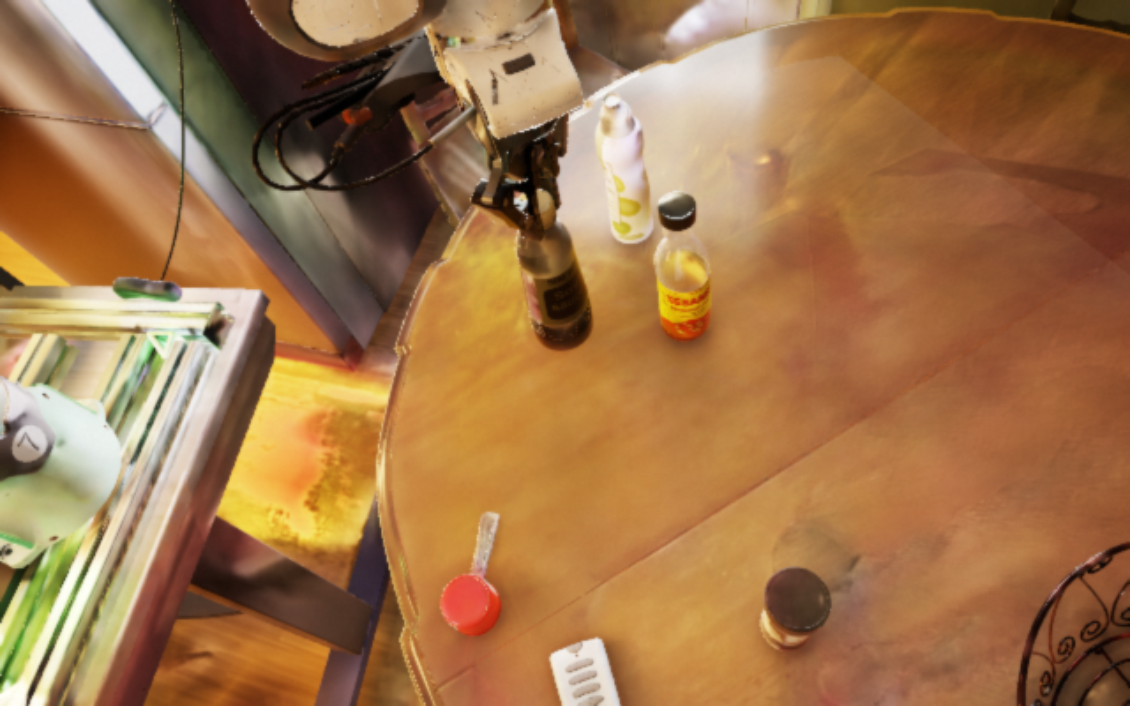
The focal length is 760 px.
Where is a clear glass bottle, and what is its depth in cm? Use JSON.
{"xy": [675, 276], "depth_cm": 74.8}
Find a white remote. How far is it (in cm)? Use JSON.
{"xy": [585, 664], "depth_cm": 68.0}
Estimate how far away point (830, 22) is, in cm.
107.6
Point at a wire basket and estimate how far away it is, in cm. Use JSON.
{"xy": [1077, 572], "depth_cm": 56.6}
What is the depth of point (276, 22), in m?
0.427
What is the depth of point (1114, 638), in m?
0.630
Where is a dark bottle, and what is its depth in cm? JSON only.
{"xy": [567, 311], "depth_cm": 76.9}
